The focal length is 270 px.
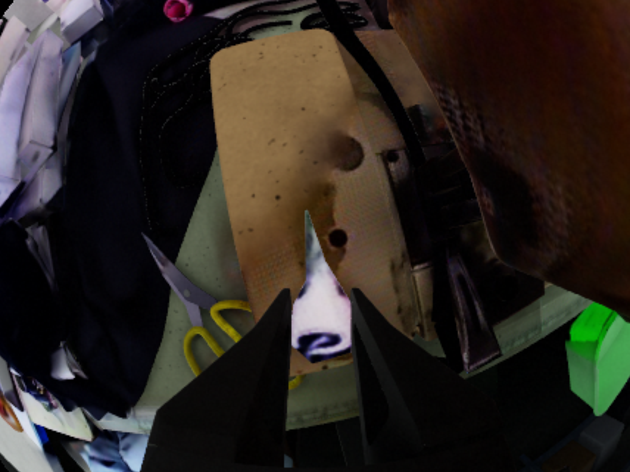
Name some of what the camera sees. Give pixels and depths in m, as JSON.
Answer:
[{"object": "black looped cord", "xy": [331, 19], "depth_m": 0.094}, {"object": "yellow handled scissors", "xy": [174, 278], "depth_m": 0.250}, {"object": "dark cloth", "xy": [131, 294], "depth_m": 0.248}]

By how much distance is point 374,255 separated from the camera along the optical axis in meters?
0.139

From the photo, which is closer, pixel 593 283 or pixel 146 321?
pixel 593 283

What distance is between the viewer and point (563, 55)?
0.054 ft

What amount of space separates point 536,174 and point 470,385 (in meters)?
0.045

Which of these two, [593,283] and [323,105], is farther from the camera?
[323,105]

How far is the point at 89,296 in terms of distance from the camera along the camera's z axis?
23.4 centimetres

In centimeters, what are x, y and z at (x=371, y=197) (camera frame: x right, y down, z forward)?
(3.0, -2.0, 14.1)

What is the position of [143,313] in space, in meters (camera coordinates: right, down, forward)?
(-0.191, 0.085, 0.250)

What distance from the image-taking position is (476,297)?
0.412 feet

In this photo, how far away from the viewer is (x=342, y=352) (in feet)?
0.354

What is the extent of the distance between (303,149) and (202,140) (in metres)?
0.176

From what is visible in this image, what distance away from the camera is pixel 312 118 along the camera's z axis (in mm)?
143

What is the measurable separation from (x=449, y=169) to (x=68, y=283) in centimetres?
41.0

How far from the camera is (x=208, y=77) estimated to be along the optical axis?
260 mm

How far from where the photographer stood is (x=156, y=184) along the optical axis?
0.835 feet

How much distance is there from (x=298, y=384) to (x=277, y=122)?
23.6cm
